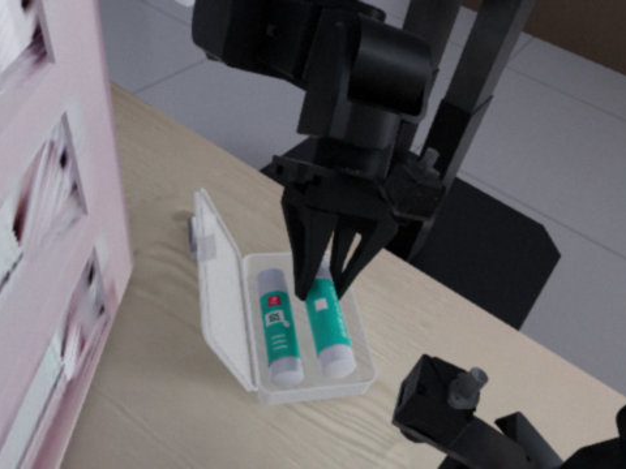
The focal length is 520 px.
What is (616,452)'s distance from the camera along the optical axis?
207 millimetres

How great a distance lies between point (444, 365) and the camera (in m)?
0.220

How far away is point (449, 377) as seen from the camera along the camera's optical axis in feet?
0.709

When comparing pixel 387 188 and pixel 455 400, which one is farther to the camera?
pixel 387 188

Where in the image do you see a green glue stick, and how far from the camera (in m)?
(322, 297), 0.386 m

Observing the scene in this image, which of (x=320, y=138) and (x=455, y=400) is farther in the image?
(x=320, y=138)

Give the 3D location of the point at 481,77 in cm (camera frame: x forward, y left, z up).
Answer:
(70.7, -22.8, 21.2)

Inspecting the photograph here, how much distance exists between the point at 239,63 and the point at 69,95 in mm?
300

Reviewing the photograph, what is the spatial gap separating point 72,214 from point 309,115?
0.173 metres

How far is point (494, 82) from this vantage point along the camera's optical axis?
759 mm

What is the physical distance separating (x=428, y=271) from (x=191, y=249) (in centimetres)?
63.7

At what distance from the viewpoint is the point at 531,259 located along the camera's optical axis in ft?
3.511

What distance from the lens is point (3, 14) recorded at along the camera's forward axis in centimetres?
21.6

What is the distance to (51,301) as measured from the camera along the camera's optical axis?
0.269 metres

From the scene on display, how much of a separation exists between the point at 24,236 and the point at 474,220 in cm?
99.0

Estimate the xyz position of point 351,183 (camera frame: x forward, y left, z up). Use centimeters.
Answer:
(36.0, -2.7, 3.5)

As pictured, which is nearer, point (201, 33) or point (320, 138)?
point (320, 138)

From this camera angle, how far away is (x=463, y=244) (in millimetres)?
1070
